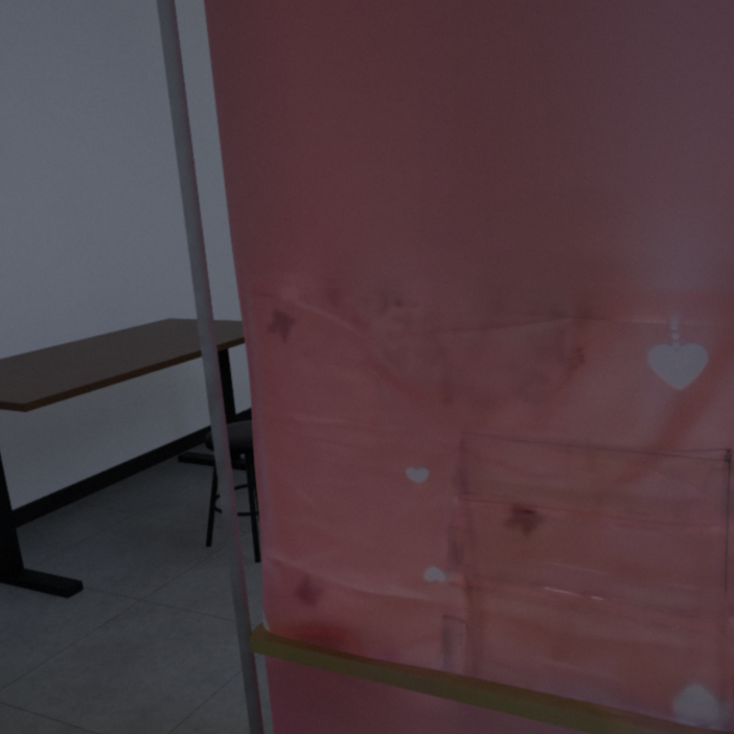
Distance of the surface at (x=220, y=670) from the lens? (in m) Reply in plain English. 2.39 m.
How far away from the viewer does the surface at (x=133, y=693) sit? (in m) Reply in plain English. The surface at (x=133, y=693) sits about 2.31 m away.
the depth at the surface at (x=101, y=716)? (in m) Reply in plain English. I'd say 2.22 m.
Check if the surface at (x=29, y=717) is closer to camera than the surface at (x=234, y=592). nope
